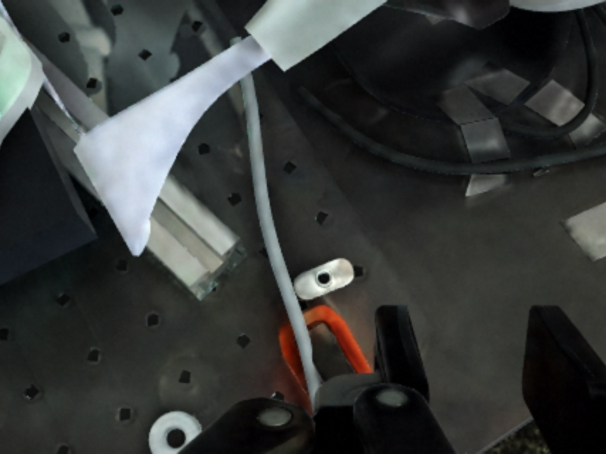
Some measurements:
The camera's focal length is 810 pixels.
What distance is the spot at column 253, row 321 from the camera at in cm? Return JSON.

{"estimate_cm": 30.7}

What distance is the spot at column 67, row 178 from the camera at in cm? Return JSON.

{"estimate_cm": 29.6}

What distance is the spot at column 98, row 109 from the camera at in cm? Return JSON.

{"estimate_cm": 30.8}

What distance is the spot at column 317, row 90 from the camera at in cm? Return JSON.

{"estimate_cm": 34.9}

